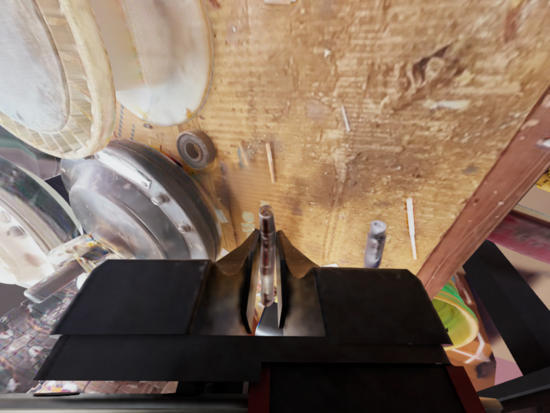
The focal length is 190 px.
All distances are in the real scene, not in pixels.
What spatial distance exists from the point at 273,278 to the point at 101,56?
0.180m

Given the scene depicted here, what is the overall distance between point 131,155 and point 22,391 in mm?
368

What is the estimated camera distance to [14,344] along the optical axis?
250mm

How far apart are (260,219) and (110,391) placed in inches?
11.77

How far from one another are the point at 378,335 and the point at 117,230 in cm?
21.9

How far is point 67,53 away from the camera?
74 mm

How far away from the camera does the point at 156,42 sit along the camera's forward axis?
0.404 feet

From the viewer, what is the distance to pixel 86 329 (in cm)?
2.7

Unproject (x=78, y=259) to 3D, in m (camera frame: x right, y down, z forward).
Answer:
(-0.151, 0.041, 0.144)

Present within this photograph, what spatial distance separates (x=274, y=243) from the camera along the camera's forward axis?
0.150 meters

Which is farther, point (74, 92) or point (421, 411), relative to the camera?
point (74, 92)

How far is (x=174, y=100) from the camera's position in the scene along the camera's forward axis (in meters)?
0.155

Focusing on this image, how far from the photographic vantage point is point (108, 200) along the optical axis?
159 mm

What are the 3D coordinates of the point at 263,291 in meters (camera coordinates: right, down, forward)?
(-0.011, 0.086, 0.190)

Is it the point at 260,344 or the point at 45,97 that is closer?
the point at 260,344

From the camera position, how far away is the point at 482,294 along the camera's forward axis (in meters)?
0.302

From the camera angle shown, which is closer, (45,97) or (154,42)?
(45,97)
